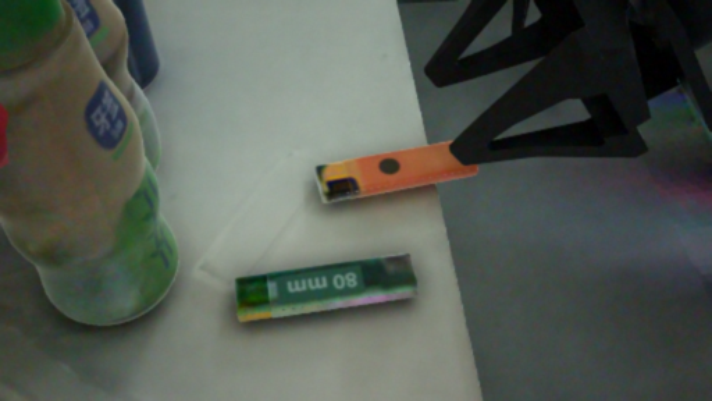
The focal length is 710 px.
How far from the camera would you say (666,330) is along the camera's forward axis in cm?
38.5

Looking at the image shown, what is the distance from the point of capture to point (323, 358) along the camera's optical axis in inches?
12.00

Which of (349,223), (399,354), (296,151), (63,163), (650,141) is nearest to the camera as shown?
(63,163)

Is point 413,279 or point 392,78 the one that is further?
point 392,78

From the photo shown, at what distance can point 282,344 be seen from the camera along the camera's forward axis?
0.309 metres

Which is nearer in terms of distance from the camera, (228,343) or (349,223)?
(228,343)

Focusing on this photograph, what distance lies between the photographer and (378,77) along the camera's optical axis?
41.3 centimetres

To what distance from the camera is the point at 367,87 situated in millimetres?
408

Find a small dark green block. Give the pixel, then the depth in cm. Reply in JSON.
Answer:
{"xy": [369, 286], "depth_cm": 31.4}

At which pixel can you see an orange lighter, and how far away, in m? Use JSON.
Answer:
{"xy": [331, 174], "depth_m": 0.355}

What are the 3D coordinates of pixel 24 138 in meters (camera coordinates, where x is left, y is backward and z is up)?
(0.104, -0.224, 0.019)

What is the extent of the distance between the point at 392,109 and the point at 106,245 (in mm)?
185

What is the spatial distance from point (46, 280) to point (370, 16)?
254 millimetres

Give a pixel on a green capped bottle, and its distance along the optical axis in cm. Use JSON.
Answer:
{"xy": [77, 181], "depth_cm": 24.0}

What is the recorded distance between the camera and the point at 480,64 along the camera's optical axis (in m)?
0.345

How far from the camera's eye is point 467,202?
440 millimetres

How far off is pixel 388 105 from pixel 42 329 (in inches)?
8.24

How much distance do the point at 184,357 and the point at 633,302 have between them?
24.5 centimetres

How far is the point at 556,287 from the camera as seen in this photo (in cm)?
40.2

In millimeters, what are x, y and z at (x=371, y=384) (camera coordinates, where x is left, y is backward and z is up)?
(-7, -298, -77)
